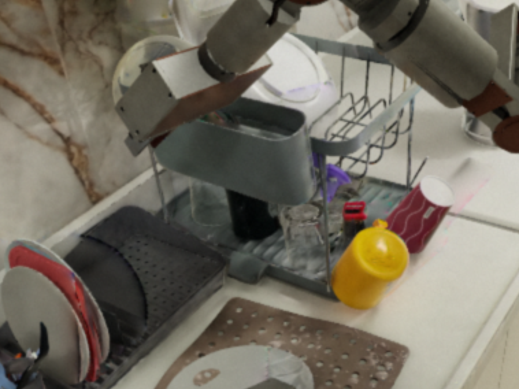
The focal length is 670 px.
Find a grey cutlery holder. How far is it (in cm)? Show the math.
Pixel: (271, 171)
Opposite edges: (229, 188), (253, 98)
Apparent size = √((253 - 229)² + (188 - 98)²) = 93 px
True size ≈ 13.1 cm
Distance = focal length × true size / apparent size = 670 × 13.1 / 93 = 94.4 cm
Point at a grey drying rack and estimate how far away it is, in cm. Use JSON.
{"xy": [373, 192], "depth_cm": 123.7}
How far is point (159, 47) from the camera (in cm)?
103.1
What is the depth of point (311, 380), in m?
0.885
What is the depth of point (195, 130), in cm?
89.7
